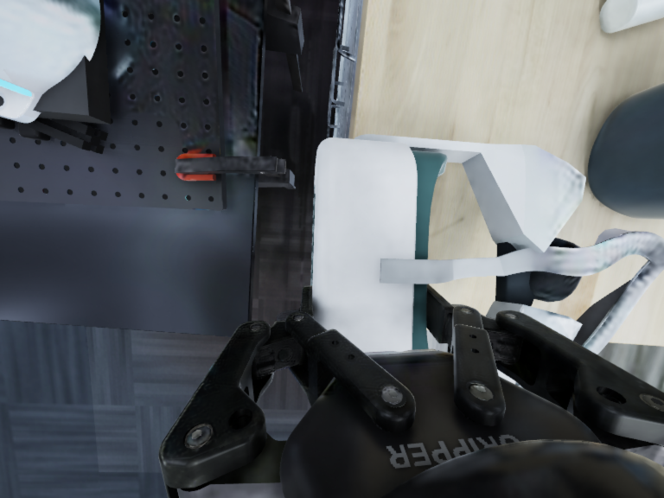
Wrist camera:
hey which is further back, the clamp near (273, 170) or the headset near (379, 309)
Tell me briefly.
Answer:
Looks like the clamp.
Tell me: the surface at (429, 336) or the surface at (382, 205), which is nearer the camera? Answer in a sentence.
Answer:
It's the surface at (382, 205).
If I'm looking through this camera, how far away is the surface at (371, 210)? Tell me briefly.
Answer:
Maybe 13.6 centimetres.
